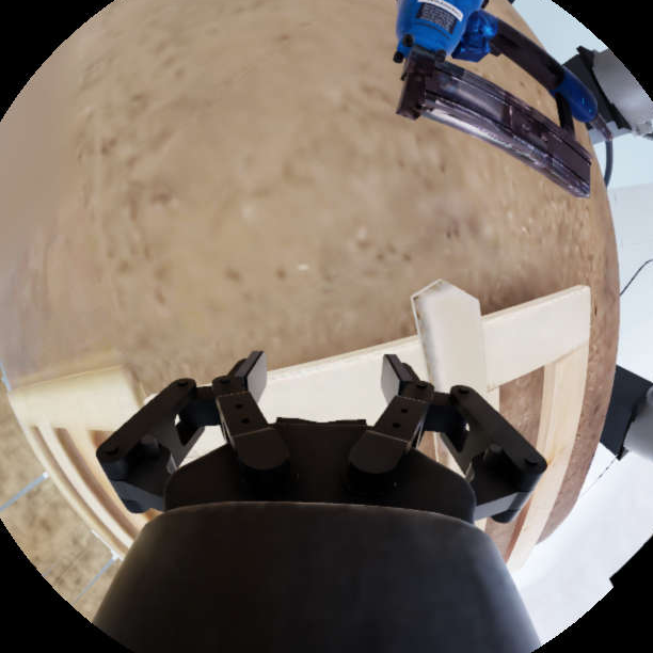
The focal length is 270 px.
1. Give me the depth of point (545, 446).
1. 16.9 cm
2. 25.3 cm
2.
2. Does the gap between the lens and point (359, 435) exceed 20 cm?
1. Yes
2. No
2.
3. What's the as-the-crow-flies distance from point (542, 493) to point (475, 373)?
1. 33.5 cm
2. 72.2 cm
1.
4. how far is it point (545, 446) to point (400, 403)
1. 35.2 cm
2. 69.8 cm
1.
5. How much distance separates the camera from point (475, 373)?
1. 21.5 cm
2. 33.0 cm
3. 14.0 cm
1.
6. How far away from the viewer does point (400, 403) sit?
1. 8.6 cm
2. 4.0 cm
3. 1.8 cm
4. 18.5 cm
1.
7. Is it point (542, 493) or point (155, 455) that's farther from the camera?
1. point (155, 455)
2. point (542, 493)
2.
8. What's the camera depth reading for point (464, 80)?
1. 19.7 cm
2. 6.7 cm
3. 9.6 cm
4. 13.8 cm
4.
